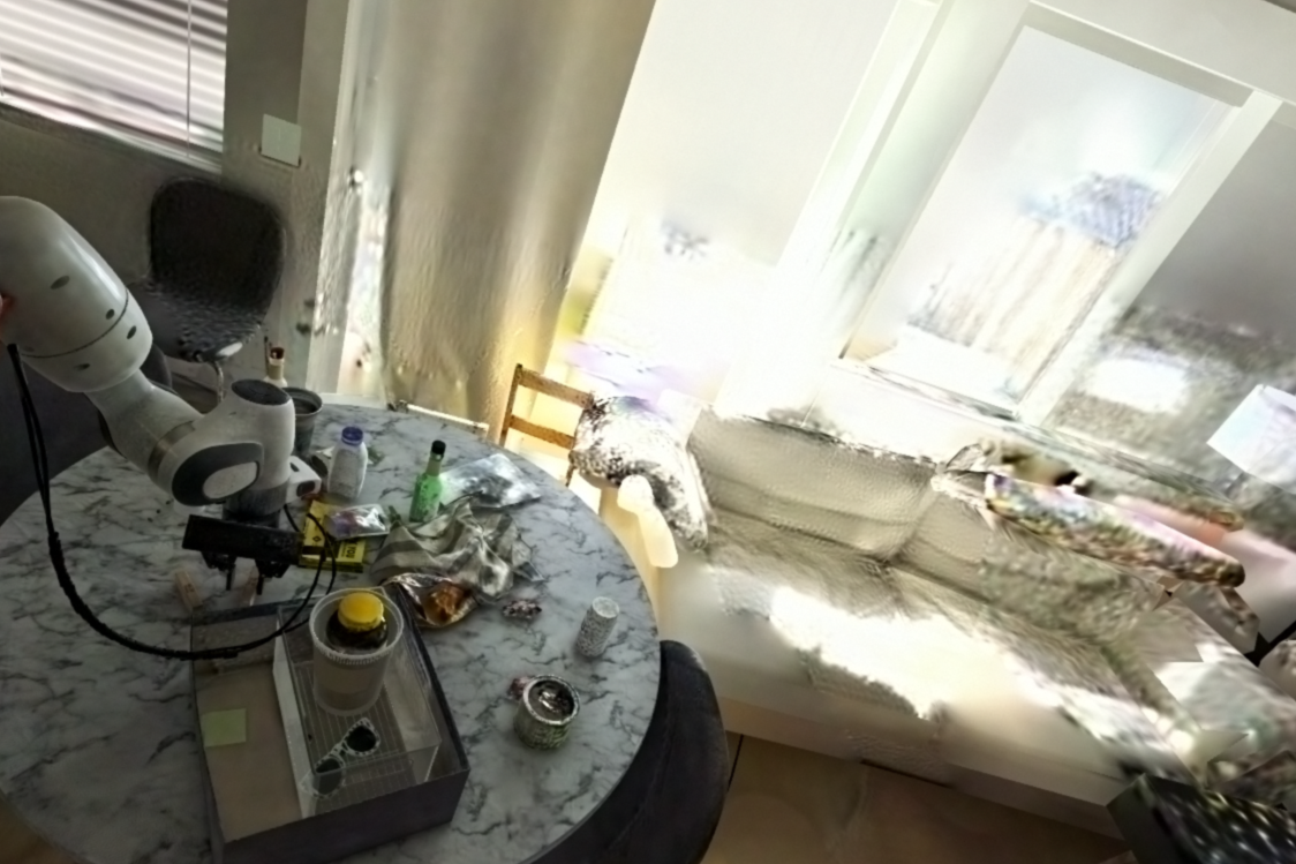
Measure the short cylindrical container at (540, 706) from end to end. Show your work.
Physical size ≈ 10.5 cm
Endpoints: (529, 746), (561, 678)
Size in the image = √((561 - 529)² + (746 - 678)²) = 75 px
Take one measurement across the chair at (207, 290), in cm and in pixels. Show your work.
Physical size ≈ 40.7 cm
Endpoints: (137, 280), (271, 300)
Size in the image = √((271 - 137)² + (300 - 280)²) = 135 px
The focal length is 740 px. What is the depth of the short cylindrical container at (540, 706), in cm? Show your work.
Depth = focal length × physical size / size in the image = 740 × 10.5 / 75 = 103.6 cm
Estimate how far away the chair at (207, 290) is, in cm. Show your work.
Depth = focal length × physical size / size in the image = 740 × 40.7 / 135 = 223.1 cm
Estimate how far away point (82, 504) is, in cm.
117.2
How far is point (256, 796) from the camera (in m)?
0.888
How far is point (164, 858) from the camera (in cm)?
80.8
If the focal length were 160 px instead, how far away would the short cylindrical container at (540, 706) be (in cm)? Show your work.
Depth = focal length × physical size / size in the image = 160 × 10.5 / 75 = 22.4 cm
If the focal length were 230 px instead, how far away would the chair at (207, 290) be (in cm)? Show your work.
Depth = focal length × physical size / size in the image = 230 × 40.7 / 135 = 69.3 cm
